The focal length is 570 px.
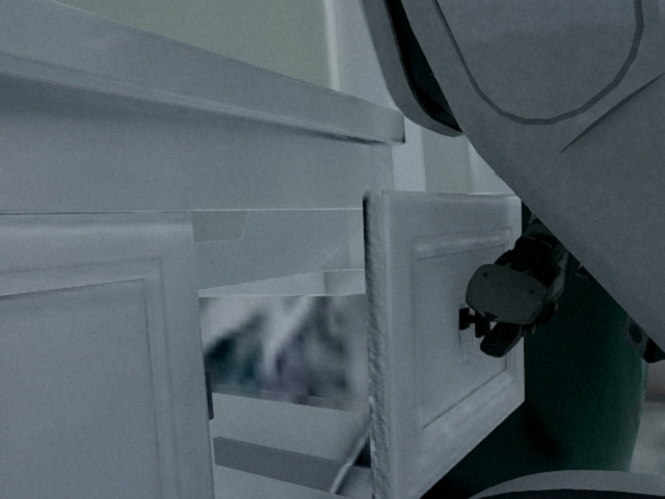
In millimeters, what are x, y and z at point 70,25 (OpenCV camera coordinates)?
(-172, -147, 372)

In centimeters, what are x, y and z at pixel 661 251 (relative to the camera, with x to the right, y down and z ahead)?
(16.5, 0.1, 28.5)

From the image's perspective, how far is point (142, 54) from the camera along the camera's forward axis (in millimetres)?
419

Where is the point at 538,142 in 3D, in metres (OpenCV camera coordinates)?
(0.114, -0.059, 0.314)

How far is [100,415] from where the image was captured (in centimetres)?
40.5

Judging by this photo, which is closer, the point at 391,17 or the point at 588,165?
the point at 588,165

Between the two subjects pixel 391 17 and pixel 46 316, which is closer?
pixel 46 316

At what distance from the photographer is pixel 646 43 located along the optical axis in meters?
0.281

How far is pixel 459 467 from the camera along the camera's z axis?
1.159m

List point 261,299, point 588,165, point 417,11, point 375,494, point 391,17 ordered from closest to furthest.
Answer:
point 588,165
point 417,11
point 375,494
point 391,17
point 261,299

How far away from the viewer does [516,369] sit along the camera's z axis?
597 millimetres

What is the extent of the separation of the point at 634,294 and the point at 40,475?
37.6cm

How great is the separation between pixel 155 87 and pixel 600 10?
0.304 meters

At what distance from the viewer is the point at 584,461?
3.563ft

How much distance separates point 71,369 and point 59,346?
0.72 inches

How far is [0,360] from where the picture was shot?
35.3cm

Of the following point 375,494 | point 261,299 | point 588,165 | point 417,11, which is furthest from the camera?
point 261,299

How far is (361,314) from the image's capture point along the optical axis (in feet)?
1.321

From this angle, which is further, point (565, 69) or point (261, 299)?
point (261, 299)

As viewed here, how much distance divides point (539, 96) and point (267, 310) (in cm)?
25.7

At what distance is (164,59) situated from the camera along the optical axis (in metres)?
0.436

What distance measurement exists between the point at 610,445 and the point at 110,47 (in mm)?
1119

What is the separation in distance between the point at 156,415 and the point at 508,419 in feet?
2.653
